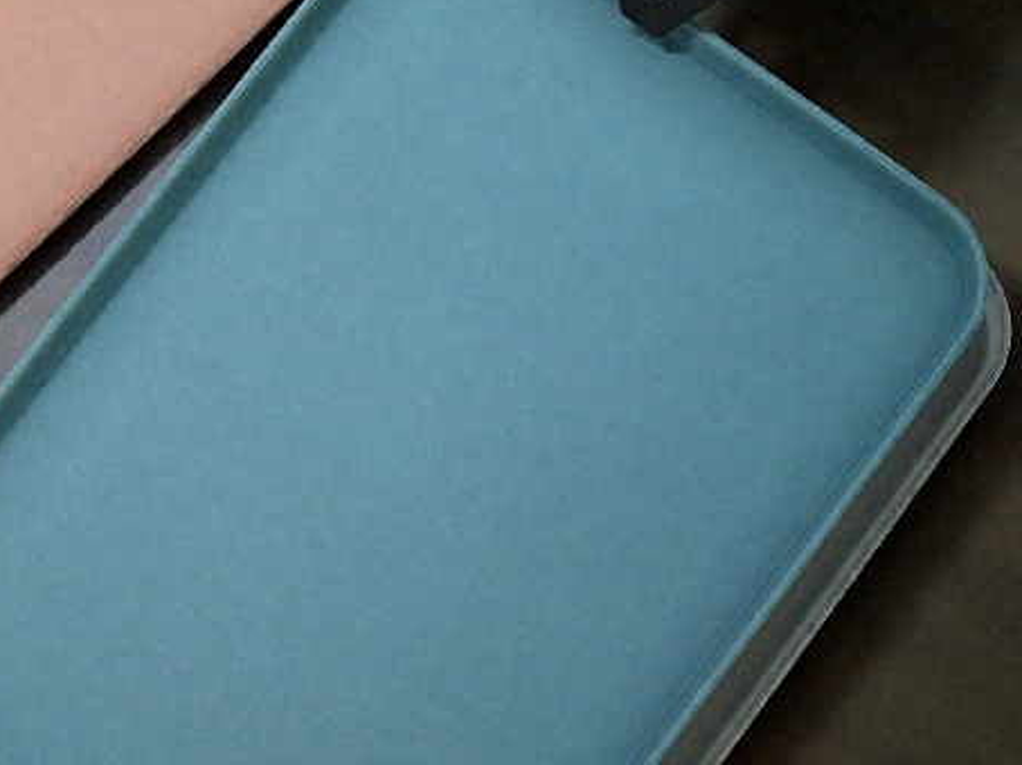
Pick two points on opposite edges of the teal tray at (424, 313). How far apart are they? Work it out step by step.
True size ≈ 21.8 cm
Edge pixels: (116, 238), (713, 686)
Size in pixels = √((713 - 116)² + (686 - 238)²) = 746 px
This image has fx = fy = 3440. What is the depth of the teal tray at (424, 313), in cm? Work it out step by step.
Distance = focal length × true size / size in pixels = 3440 × 21.8 / 746 = 100.5 cm
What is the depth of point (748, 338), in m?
0.999
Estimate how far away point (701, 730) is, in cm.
101.4
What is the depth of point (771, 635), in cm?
101.8
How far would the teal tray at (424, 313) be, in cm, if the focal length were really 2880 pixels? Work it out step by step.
Distance = focal length × true size / size in pixels = 2880 × 21.8 / 746 = 84.2 cm
